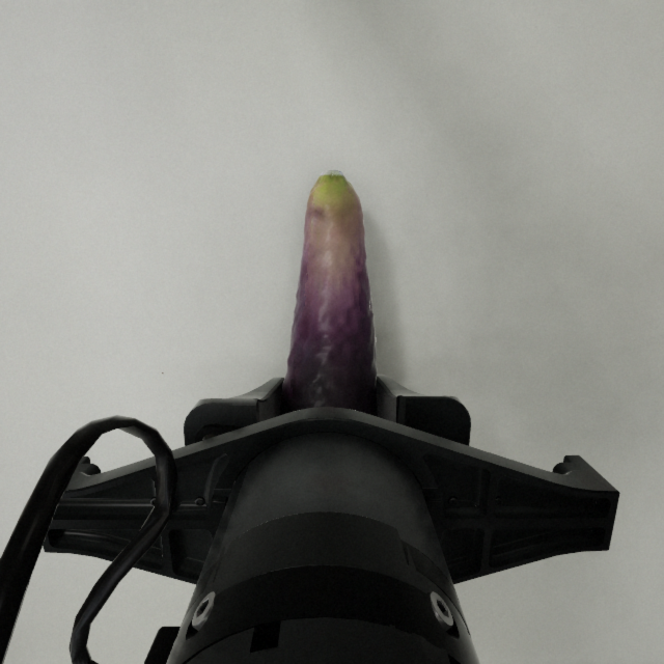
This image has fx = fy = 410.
Prompt: the purple eggplant seen at (335,306) vs the spot at (577,237), which is further away
Response: The spot at (577,237).

Prompt: Depth estimate for the spot at (534,461), please. (Unit: centimetres)
Response: 24 cm.

Prompt: From the camera, how far is the spot at (312,340) (centimetres)?
Response: 17 cm.

Prompt: For this image, is the spot at (586,439) less than 40 cm away from the camera? (Y/N)
Response: Y.

Prompt: distance camera the spot at (202,287)
(Unit: centimetres)
Response: 23 cm.

Prompt: Work out how far the spot at (442,58) is from the camera's viewpoint. (Unit: centimetres)
Response: 22 cm.

